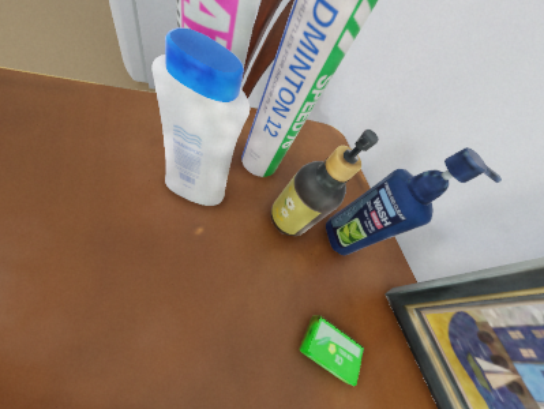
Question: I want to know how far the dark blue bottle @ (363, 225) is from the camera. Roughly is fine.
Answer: I'd say 29 centimeters.

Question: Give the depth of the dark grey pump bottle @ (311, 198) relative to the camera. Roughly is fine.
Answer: Looks like 25 centimeters.

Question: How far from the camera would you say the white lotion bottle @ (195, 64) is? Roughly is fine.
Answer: Around 15 centimeters.

